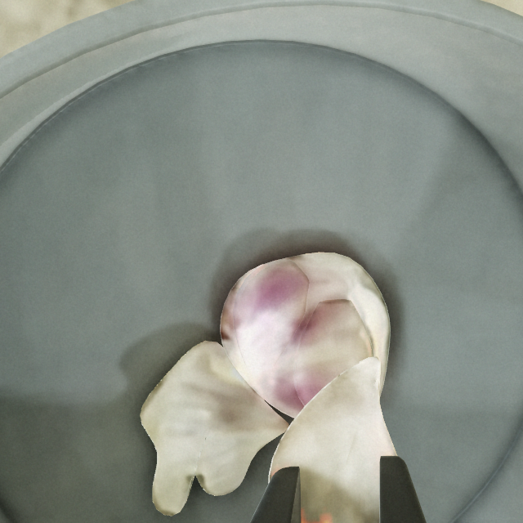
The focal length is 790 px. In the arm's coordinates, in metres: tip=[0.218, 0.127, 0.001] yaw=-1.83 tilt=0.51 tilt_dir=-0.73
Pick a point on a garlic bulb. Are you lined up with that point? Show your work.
Garlic bulb: at (270, 357)
Spot straight below the gripper: (274, 314)
Error right in the picture ≈ -0.001 m
Error up in the picture ≈ -0.013 m
Picture right, in the arm's axes = (cos(yaw), sin(yaw)) = (cos(-1.83), sin(-1.83)) = (-0.256, -0.967)
Picture up, in the arm's axes = (-sin(yaw), cos(yaw)) = (0.967, -0.256)
Move = error right × picture right + error up × picture up = -0.001 × (-0.256, -0.967) + (-0.013) × (0.967, -0.256) = (-0.012, 0.004) m
New position = tip + move = (0.218, 0.127) + (-0.012, 0.004) = (0.206, 0.131) m
Distance to move = √((-0.012)² + 0.004²) = 0.013 m
Lined up (within 0.02 m)? 0.013 < 0.02, so yes
